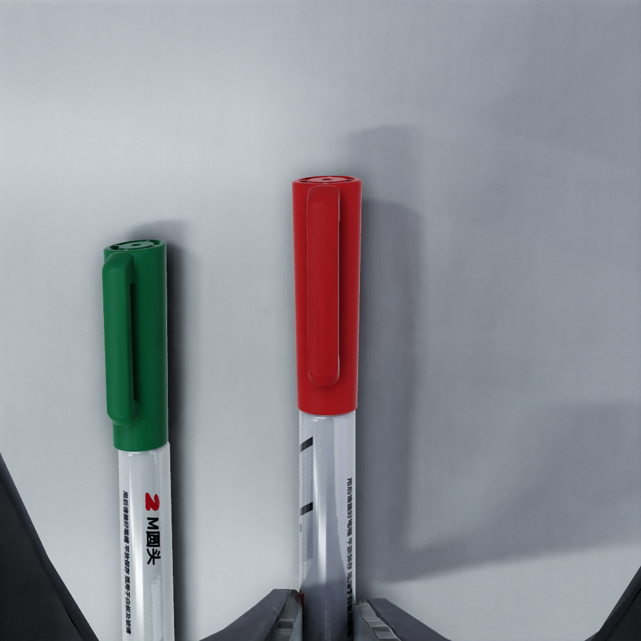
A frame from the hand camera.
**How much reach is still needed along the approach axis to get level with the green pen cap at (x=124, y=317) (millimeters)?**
21 mm from the fingertips.

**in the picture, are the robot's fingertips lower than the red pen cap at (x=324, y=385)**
Yes.

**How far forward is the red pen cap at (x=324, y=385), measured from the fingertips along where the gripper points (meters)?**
That'd be 0.006 m.

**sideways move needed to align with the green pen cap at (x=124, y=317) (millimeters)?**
38 mm to the left, roughly.

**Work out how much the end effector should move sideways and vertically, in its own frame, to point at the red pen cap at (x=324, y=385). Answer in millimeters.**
Move the gripper 1 mm to the left and 40 mm up.

